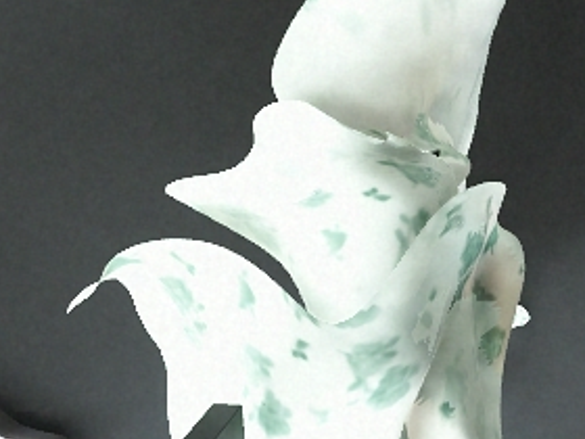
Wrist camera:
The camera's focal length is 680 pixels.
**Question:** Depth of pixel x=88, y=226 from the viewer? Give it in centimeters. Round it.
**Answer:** 38 cm

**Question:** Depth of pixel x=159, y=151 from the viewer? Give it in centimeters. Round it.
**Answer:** 38 cm

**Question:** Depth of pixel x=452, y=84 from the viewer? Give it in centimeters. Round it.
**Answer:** 20 cm

